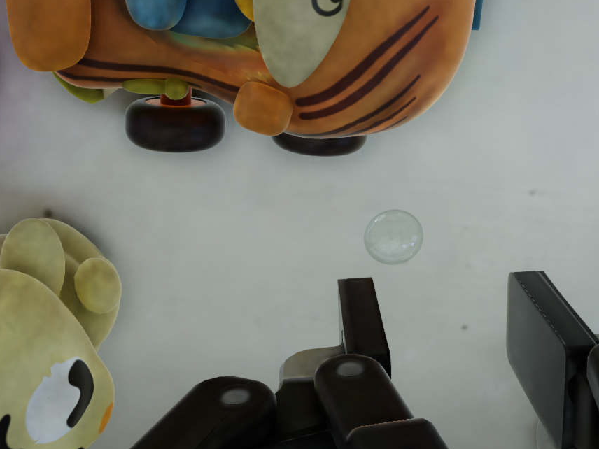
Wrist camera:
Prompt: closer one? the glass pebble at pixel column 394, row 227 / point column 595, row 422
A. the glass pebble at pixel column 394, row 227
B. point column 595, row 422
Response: B

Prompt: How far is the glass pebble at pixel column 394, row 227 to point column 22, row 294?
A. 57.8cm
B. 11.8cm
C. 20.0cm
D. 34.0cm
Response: B

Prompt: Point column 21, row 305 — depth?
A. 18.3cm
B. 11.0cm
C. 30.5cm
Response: A

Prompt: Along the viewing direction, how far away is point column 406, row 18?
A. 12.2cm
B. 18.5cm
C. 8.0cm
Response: B

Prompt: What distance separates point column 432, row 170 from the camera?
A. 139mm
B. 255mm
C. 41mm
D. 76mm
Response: B

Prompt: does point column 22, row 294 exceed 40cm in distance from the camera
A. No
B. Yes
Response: A

